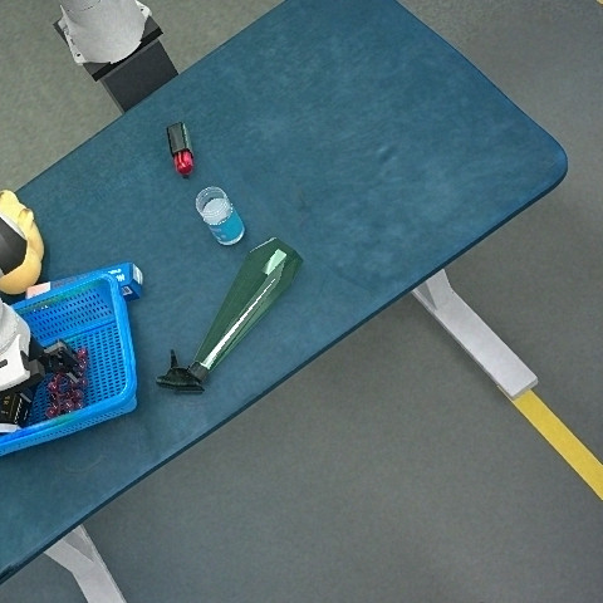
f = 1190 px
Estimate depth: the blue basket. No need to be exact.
The blue basket appears at a camera distance of 2.0 m.

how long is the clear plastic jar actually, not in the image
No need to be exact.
A ruler laid along the clear plastic jar would read about 0.1 m.

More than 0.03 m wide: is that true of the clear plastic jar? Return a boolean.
true

